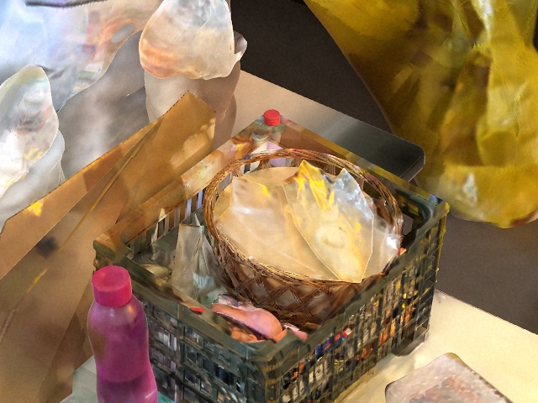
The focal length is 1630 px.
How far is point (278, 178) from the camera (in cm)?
231.4
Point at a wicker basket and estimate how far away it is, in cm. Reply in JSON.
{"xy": [366, 176], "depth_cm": 231.5}
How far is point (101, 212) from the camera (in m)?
2.39
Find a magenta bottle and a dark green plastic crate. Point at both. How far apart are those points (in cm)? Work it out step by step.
Magenta bottle: at (136, 382), depth ≈ 220.3 cm
Dark green plastic crate: at (276, 376), depth ≈ 208.1 cm
Difference in the image plane ≈ 19.1 cm
Depth difference = 220.3 - 208.1 = 12.2 cm
Straight-line distance = √(difference in the image plane² + depth difference²) = √(19.1² + 12.2²) = 22.7 cm
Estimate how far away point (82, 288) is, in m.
2.34
